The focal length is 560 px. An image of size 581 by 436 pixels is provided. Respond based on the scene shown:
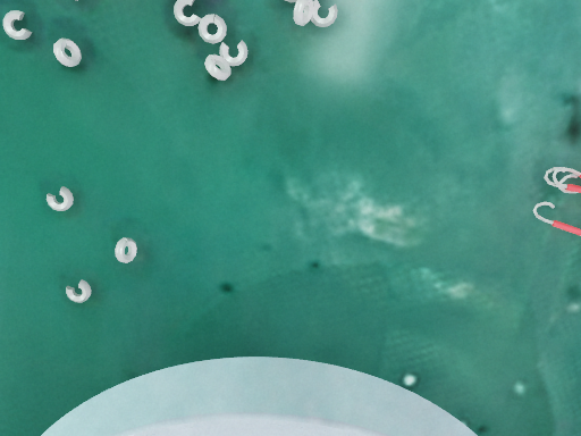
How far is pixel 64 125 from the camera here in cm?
12.7

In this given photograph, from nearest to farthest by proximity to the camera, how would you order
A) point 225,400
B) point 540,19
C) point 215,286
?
1. point 225,400
2. point 540,19
3. point 215,286

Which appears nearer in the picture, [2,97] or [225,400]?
[225,400]

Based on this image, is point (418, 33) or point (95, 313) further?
point (95, 313)

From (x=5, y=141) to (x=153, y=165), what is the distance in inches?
1.35

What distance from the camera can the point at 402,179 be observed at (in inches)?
5.07

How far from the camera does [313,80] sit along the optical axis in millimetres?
123

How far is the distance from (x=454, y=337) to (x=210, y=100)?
83 mm

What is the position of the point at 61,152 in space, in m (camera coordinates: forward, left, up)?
(0.129, 0.053, 0.015)

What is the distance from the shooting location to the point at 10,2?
0.119 metres

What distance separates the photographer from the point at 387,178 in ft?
0.422

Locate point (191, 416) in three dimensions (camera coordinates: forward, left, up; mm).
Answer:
(77, 14, -27)

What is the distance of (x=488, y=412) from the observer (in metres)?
0.147

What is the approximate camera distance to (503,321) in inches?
5.46

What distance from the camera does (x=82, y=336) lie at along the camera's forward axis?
0.470ft

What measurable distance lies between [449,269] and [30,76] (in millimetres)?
106

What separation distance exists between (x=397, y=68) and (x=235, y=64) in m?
0.035
